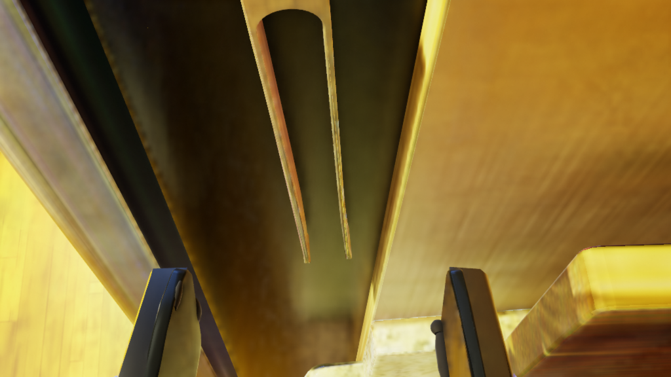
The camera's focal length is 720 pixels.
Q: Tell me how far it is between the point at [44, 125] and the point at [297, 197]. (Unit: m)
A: 0.107m
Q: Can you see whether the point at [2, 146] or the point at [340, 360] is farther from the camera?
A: the point at [340, 360]
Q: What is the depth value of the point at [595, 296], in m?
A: 0.259m
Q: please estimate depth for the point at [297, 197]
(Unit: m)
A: 0.317m
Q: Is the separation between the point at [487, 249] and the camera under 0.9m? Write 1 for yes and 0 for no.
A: 1
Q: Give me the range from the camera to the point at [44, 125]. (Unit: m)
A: 0.283m
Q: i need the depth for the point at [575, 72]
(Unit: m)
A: 0.243m
